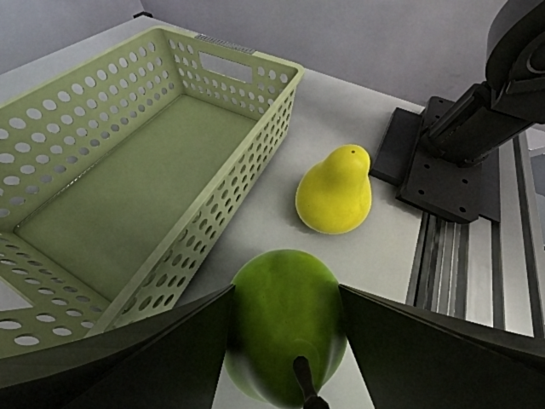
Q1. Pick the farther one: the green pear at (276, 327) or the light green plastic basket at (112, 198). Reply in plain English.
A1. In this photo, of the green pear at (276, 327) and the light green plastic basket at (112, 198), the more distant one is the light green plastic basket.

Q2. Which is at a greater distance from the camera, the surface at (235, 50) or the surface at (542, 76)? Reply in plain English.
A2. Ranking the surface at (235, 50) and the surface at (542, 76) by depth, the farther comes out as the surface at (235, 50).

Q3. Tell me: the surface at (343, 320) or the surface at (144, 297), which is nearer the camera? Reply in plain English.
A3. When the surface at (343, 320) and the surface at (144, 297) are compared by distance to the camera, the closer is the surface at (343, 320).

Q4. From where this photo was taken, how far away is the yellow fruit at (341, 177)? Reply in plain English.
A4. The photo places the yellow fruit at (341, 177) at a depth of 130 millimetres.

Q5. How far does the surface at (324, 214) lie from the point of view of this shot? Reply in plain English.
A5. The z-distance from the camera to the surface at (324, 214) is 149 millimetres.

